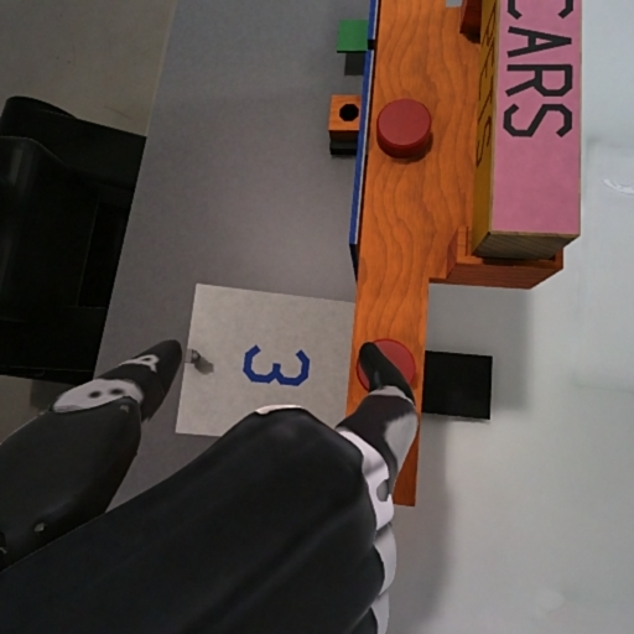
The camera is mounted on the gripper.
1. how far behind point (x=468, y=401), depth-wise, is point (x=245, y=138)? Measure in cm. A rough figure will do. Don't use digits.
Seven centimetres
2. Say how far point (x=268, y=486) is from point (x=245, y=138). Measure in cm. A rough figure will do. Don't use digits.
Thirty-eight centimetres
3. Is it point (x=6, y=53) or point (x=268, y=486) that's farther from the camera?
Point (x=6, y=53)
